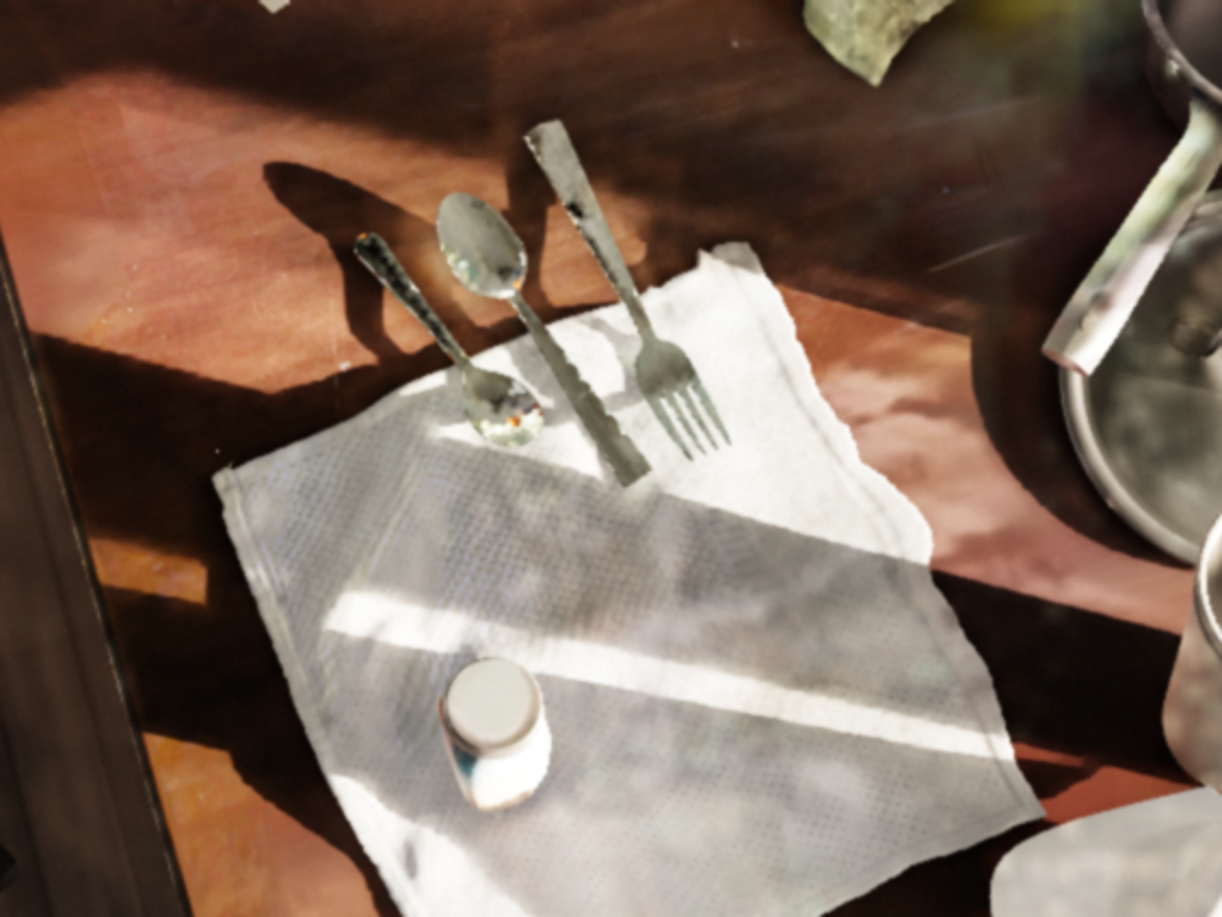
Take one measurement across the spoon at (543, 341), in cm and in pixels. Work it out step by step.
Actual size ≈ 16.0 cm
Edges: (447, 196), (635, 479)
Size in the image = √((635 − 447)² + (479 − 196)²) = 340 px
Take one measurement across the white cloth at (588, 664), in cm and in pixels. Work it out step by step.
Actual size ≈ 29.4 cm
Edges: (328, 784), (920, 512)
Size in the image = √((920 − 328)² + (784 − 512)²) = 651 px
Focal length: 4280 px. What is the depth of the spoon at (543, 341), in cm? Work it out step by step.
Distance = focal length × actual size ÷ size in the image = 4280 × 16.0 ÷ 340 = 201.4 cm
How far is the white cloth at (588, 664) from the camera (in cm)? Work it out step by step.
Distance = focal length × actual size ÷ size in the image = 4280 × 29.4 ÷ 651 = 193.3 cm
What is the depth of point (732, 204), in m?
1.982
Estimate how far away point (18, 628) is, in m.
2.711
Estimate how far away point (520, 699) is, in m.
1.791
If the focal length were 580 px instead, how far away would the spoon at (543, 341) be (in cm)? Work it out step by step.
Distance = focal length × actual size ÷ size in the image = 580 × 16.0 ÷ 340 = 27.3 cm
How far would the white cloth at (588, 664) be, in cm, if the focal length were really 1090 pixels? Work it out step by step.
Distance = focal length × actual size ÷ size in the image = 1090 × 29.4 ÷ 651 = 49.2 cm
